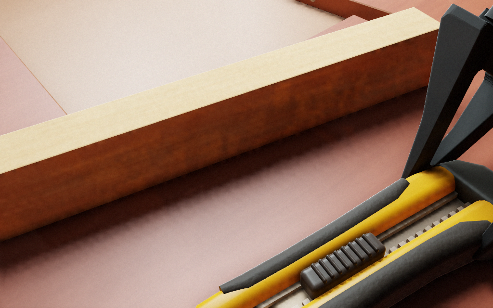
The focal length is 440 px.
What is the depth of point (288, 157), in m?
0.232
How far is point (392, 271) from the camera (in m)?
0.159
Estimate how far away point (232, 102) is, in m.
0.211
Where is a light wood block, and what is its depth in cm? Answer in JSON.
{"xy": [133, 147], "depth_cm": 20.3}
